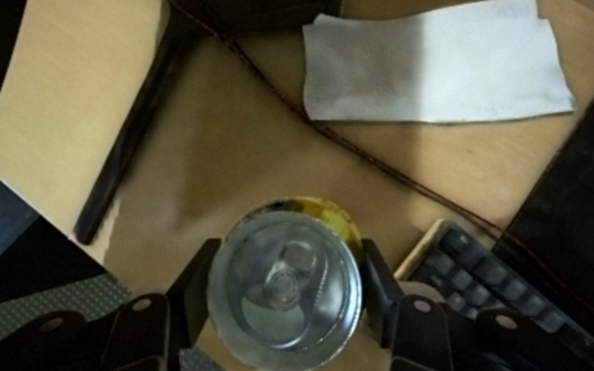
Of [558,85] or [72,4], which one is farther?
[72,4]

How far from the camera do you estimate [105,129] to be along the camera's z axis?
27.3 centimetres

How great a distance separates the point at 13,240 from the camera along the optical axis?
574 millimetres

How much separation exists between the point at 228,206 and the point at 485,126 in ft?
0.983

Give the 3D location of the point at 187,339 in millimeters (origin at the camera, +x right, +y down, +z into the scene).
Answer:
(-35, 49, 78)

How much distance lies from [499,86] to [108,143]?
0.448m

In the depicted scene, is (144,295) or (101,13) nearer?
(144,295)

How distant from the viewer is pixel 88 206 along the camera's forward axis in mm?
255

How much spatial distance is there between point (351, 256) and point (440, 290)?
18.1 cm

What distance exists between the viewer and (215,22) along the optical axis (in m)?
0.258

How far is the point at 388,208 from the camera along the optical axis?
9.99 inches

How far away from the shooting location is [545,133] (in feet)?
0.849

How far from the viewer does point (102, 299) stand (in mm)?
1000

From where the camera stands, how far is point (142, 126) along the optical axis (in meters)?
0.262

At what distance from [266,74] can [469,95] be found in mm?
234

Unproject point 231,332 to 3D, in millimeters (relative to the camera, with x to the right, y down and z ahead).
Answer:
(-23, 52, 86)

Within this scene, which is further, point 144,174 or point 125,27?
point 125,27
